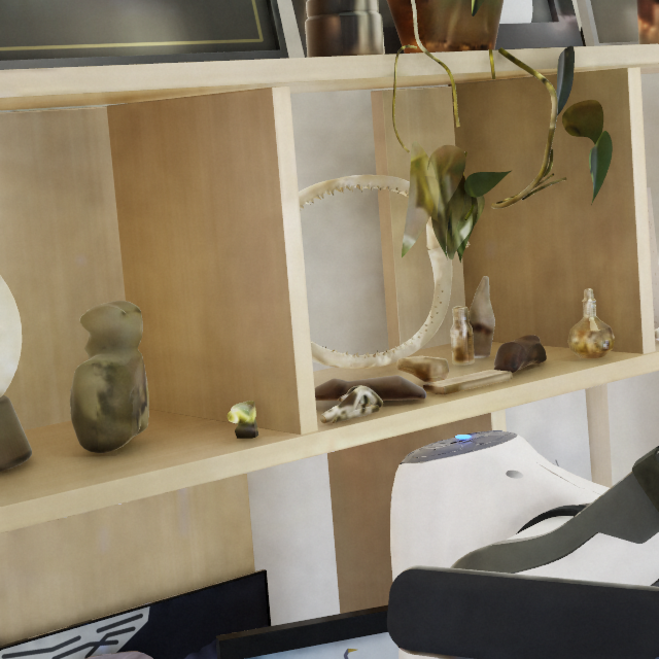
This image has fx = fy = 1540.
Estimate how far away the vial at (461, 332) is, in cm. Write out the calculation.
Actual span ≈ 5.4 cm
Opposite edges: (460, 305), (463, 365)
Span in the image = √((463 - 460)² + (365 - 305)²) = 60 px
Distance from the camera = focal length × actual span / span in the image = 1540 × 5.4 / 60 = 138.6 cm
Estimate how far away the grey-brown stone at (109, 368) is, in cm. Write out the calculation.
Actual span ≈ 11.0 cm
Opposite edges: (109, 301), (109, 452)
Span in the image = 452 - 301 = 151 px
Distance from the camera = focal length × actual span / span in the image = 1540 × 11.0 / 151 = 112.2 cm
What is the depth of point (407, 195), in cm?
140.8
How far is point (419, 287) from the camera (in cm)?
150.6
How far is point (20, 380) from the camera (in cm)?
124.1
